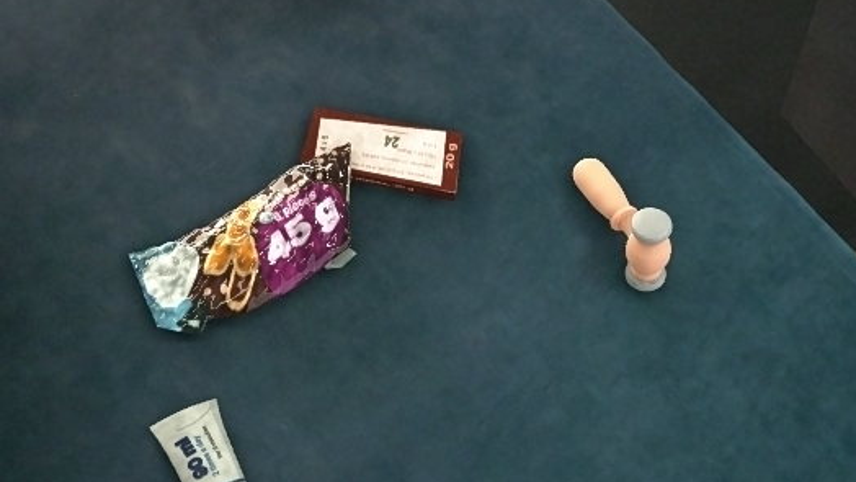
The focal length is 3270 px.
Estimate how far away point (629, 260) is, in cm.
261.6
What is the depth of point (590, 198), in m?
2.650
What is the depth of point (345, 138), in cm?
266.3
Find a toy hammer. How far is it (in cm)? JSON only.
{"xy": [646, 254], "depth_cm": 260.2}
